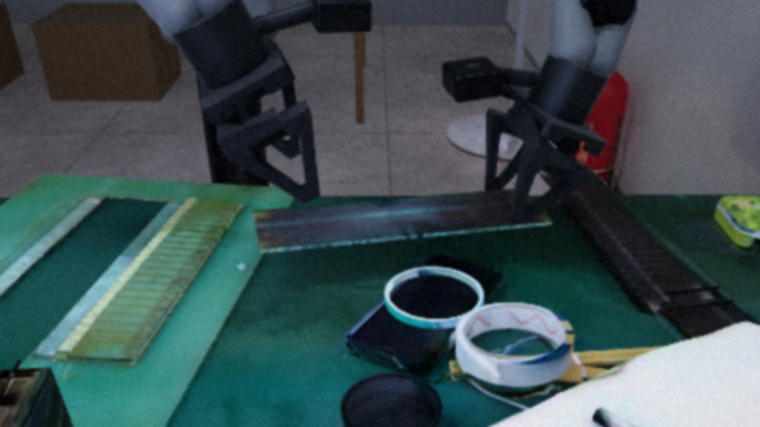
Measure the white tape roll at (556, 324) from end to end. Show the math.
Actual span ≈ 8.5 cm
Edges: (455, 344), (573, 344)
Span in the image = 573 - 455 = 118 px
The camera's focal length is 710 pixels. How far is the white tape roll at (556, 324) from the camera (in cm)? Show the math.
Depth = focal length × actual span / span in the image = 710 × 8.5 / 118 = 51.1 cm
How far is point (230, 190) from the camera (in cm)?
78.0
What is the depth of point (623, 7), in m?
0.591
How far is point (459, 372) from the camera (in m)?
0.522
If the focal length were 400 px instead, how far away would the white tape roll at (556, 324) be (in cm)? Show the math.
Depth = focal length × actual span / span in the image = 400 × 8.5 / 118 = 28.8 cm
